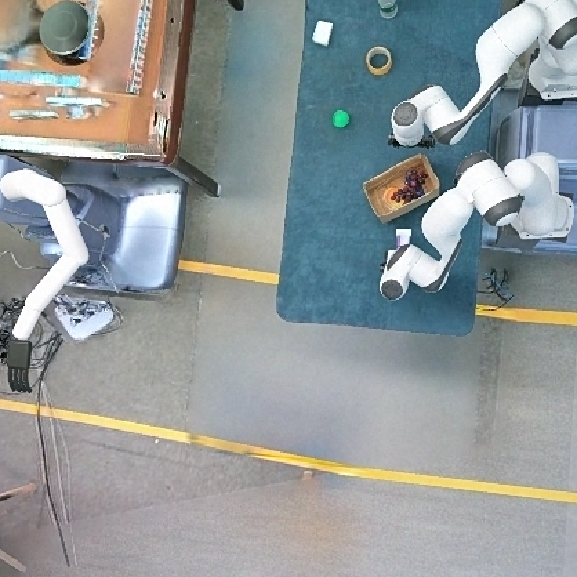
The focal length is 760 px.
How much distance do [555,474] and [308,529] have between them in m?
1.12

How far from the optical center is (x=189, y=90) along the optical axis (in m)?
3.77

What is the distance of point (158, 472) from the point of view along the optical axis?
3.65 metres

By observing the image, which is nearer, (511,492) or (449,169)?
(449,169)

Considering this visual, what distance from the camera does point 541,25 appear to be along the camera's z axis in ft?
6.57

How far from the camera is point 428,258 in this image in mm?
2370

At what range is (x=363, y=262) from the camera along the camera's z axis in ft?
9.13

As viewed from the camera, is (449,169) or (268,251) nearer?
(449,169)

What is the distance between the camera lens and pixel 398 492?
3423 millimetres

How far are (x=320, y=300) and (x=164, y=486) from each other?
1415mm

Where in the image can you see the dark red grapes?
[418, 181]

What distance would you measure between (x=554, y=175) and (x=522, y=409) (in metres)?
1.38

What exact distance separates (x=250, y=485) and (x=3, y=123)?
75.66 inches

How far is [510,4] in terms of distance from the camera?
11.446 feet

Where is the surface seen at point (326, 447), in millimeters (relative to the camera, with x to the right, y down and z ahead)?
(174, 729, 3501)

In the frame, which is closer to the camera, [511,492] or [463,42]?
[463,42]

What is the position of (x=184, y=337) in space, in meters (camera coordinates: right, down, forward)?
(-0.501, 0.235, 3.675)

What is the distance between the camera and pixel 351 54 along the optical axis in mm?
2850
